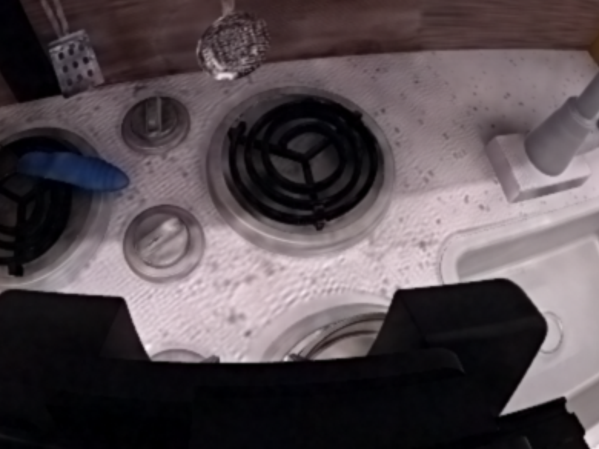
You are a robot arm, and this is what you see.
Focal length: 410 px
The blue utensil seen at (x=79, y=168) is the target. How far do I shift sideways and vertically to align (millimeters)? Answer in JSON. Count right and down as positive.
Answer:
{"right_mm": -111, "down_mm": -28}
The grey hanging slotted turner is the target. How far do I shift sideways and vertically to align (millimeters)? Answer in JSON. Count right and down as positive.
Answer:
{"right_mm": -104, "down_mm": -80}
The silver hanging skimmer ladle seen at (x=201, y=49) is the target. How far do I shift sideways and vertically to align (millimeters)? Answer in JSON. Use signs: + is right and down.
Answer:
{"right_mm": -28, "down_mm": -99}
